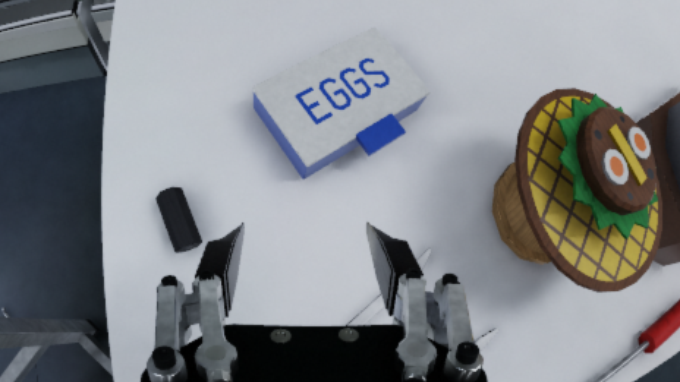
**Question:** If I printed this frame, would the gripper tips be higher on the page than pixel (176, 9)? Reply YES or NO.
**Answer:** NO.

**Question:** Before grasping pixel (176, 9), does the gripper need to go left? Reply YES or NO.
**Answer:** YES

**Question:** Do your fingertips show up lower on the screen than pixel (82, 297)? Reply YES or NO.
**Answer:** NO.

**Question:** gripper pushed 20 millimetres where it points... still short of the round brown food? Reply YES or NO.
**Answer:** NO

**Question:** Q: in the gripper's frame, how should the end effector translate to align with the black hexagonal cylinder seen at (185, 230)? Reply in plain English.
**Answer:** I'd say 84 millimetres to the left and 41 millimetres down.

